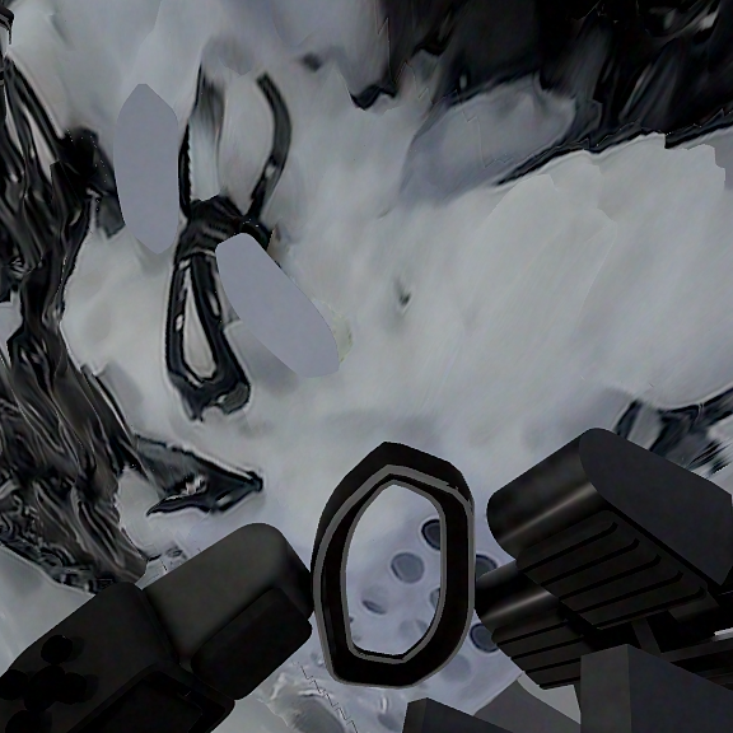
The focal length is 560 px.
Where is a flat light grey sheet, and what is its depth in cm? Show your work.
Location: (261, 284)
Edges: (217, 246), (331, 372)
Size in the image = √((331 - 217)² + (372 - 246)²) = 170 px
Physical size ≈ 5.6 cm
Depth = focal length · physical size / size in the image = 560 · 5.6 / 170 = 18.4 cm
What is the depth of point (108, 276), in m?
0.214
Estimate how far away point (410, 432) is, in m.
0.223
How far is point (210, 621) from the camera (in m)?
0.091
